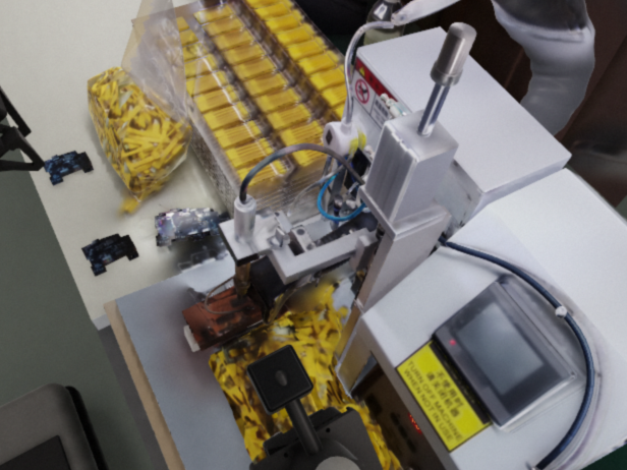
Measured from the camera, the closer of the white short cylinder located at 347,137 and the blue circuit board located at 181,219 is the white short cylinder.
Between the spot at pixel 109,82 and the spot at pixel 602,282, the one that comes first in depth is the spot at pixel 602,282.
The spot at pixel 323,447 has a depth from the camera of 429 mm.
